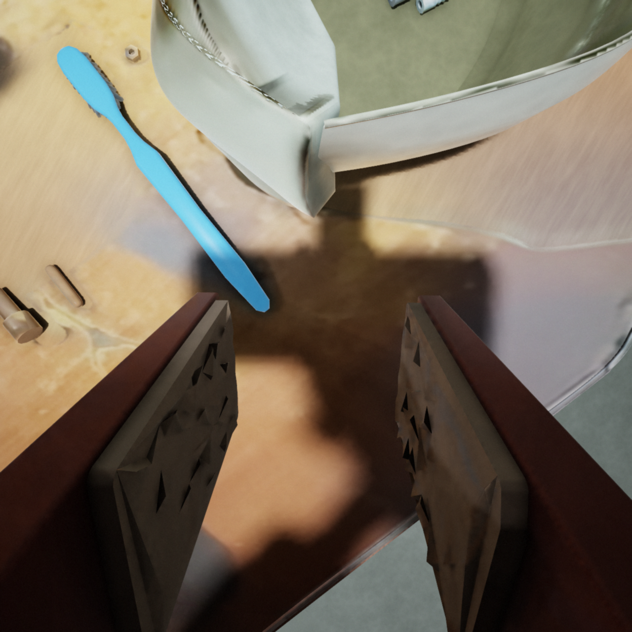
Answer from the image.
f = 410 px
The horizontal and vertical correction to target point (346, 103) is 1.2cm to the right and 5.7cm up.
Straight-line range from the fingertips to the metal bolt near (13, 317): 22.7cm.
For the fingertips to be even with point (404, 61), the arm must advance 21.5cm.
Lining my fingers up with the blue toothbrush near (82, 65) takes a sideways move of 12.8cm to the left.
The end effector points straight at point (225, 3) after shifting 2.7cm to the left and 7.0cm up.
The straight-line distance between the gripper tips and the small metal rod near (67, 294) is 21.6cm.
In the wrist camera image, the vertical offset of the blue toothbrush from the gripper's pointing line is 7.4cm up.
In the wrist view, the vertical jog that puts the tool tip in line with point (404, 61) is 8.0cm up.
